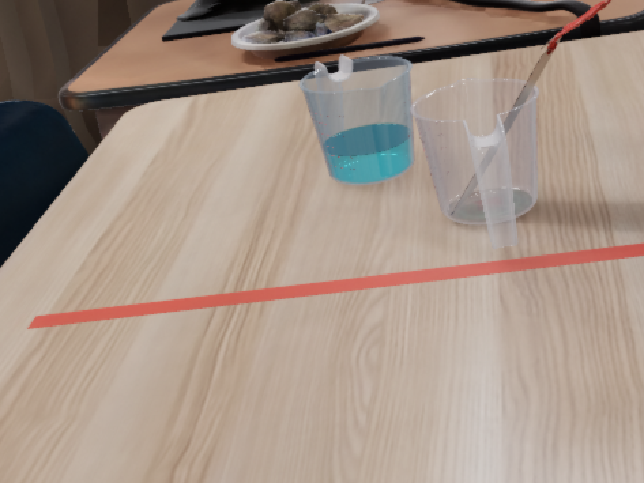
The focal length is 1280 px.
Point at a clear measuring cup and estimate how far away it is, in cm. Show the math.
Position in the image: (479, 131)
Endpoints: (427, 162), (537, 163)
Span in the image = √((537 − 427)² + (163 − 162)²) = 110 px
Actual span ≈ 8.0 cm
Distance = focal length × actual span ÷ span in the image = 1280 × 8.0 ÷ 110 = 93.1 cm
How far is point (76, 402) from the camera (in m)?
0.792
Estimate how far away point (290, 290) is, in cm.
89.0
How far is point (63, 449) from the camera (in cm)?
74.1
